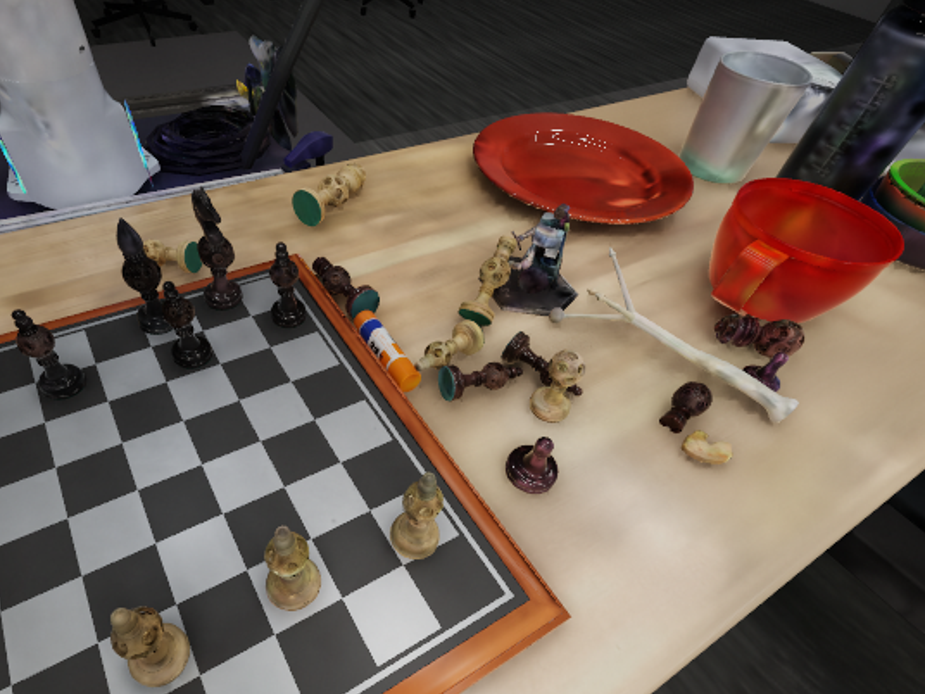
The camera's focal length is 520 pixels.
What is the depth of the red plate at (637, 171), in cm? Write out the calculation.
Physical size ≈ 25.5 cm
Opposite edges: (474, 141), (691, 195)
Apparent size = sqrt((691 - 474)^2 + (195 - 141)^2) = 224 px
Depth = focal length * physical size / apparent size = 520 * 25.5 / 224 = 59.2 cm
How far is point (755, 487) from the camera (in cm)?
37.6
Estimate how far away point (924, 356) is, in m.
0.48
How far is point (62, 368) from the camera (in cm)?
35.2
